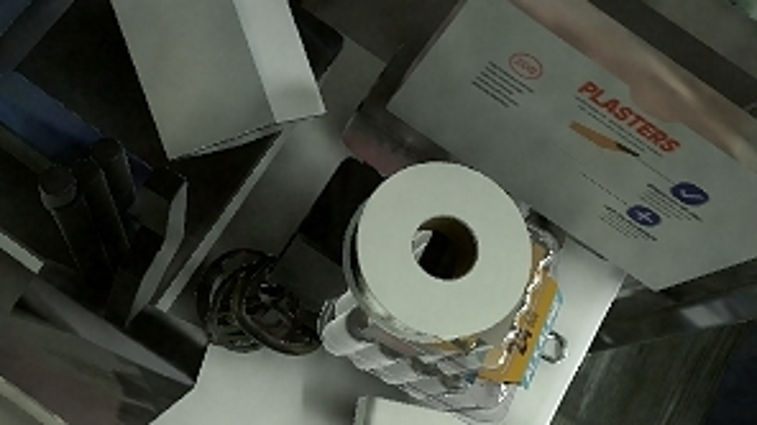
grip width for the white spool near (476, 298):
6.3 cm
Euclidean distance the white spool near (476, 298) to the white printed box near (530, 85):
8.3 cm
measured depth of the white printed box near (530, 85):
29.9 cm
